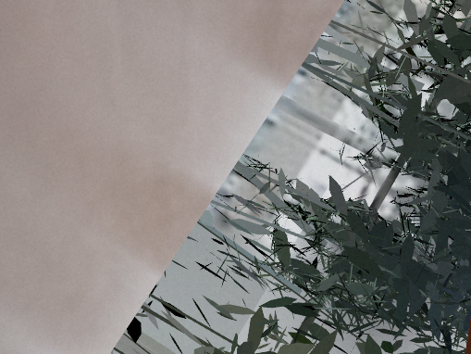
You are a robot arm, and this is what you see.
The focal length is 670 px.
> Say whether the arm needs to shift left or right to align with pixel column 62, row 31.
Left for pixel column 62, row 31.
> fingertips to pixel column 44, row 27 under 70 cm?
Yes.
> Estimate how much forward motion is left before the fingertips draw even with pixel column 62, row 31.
Close to 0.298 m.
